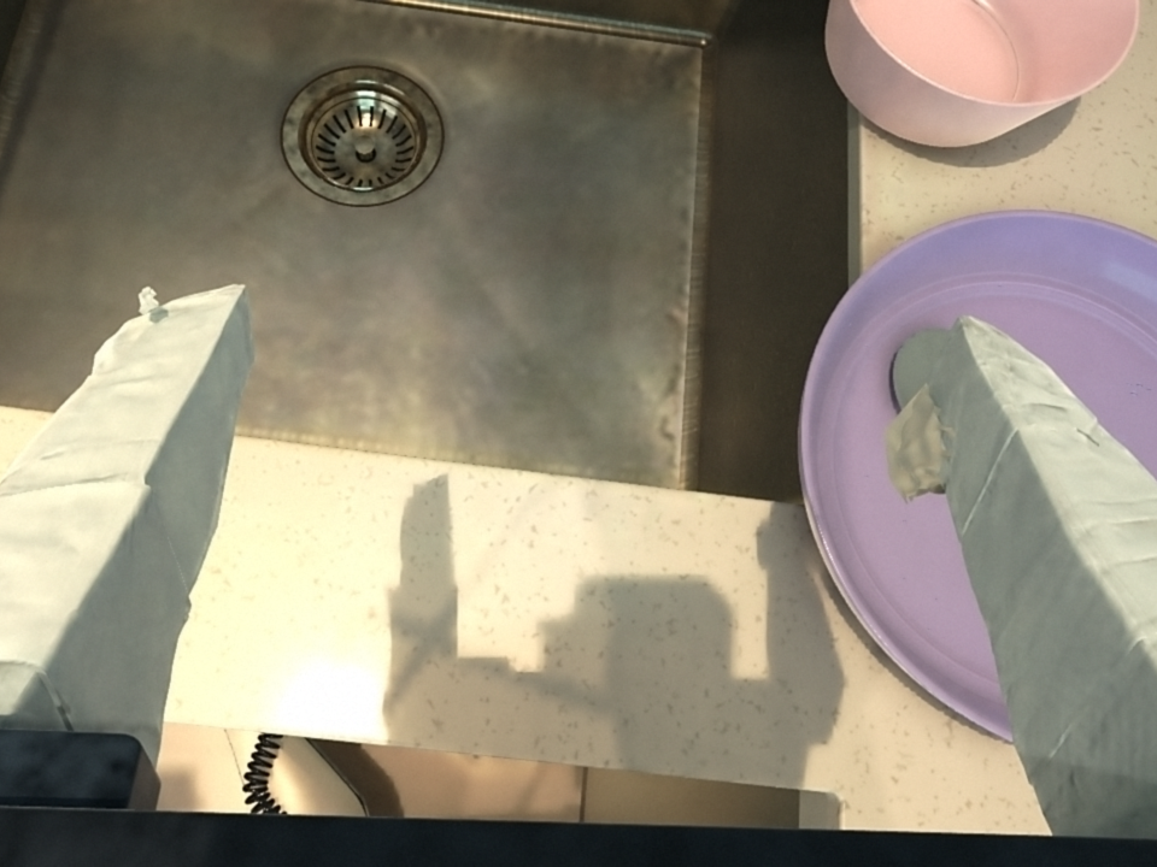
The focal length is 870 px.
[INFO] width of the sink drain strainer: 0.079 metres
